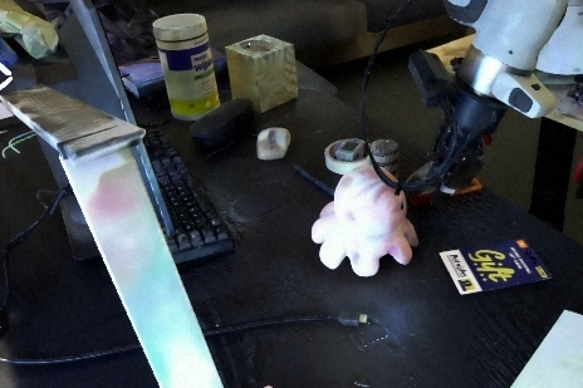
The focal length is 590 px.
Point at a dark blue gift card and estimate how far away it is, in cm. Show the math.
Pixel: (509, 271)
Endpoints: (449, 274), (538, 258)
Apparent size = sqrt((538 - 449)**2 + (274 - 258)**2) = 90 px
Actual size ~ 13.4 cm
Depth = focal length * actual size / apparent size = 590 * 13.4 / 90 = 87.8 cm
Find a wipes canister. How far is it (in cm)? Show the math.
Pixel: (189, 49)
Endpoints: (163, 71), (212, 62)
Apparent size = sqrt((212 - 163)**2 + (71 - 62)**2) = 50 px
Actual size ~ 10.4 cm
Depth = focal length * actual size / apparent size = 590 * 10.4 / 50 = 122.7 cm
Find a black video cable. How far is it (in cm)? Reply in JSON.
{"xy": [347, 319], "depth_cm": 75.9}
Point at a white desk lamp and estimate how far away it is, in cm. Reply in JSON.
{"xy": [92, 134], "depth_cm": 37.5}
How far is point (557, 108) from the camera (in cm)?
118.5
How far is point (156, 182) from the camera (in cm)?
75.1
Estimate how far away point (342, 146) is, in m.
1.105
